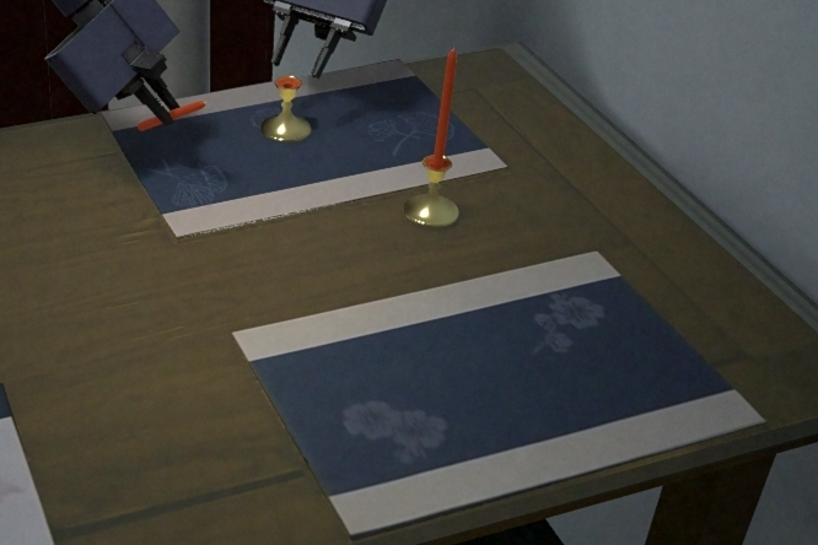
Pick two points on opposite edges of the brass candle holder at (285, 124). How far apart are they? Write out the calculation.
Physical span ≈ 8.5 cm
Opposite edges: (285, 76), (285, 142)
Span in the image = 142 − 76 = 66 px
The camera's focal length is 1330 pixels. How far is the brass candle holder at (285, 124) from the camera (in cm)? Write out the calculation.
Distance from the camera = focal length × physical span / span in the image = 1330 × 8.5 / 66 = 171.3 cm
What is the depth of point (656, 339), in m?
1.418
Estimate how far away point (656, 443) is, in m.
1.292
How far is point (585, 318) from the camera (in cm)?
144.4
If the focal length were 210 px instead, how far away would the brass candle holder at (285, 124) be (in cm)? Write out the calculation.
Distance from the camera = focal length × physical span / span in the image = 210 × 8.5 / 66 = 27.0 cm
